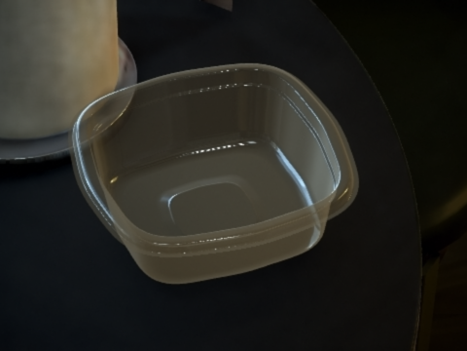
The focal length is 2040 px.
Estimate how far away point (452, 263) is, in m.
2.405
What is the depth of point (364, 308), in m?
1.311
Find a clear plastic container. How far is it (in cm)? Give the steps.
Location: (164, 163)
Endpoints: (93, 211), (341, 128)
Size in the image = sqrt((341 - 93)**2 + (211 - 128)**2) = 262 px
Physical size ~ 17.7 cm
Distance from the camera = focal length * physical size / size in the image = 2040 * 17.7 / 262 = 137.8 cm
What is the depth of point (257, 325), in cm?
130.0
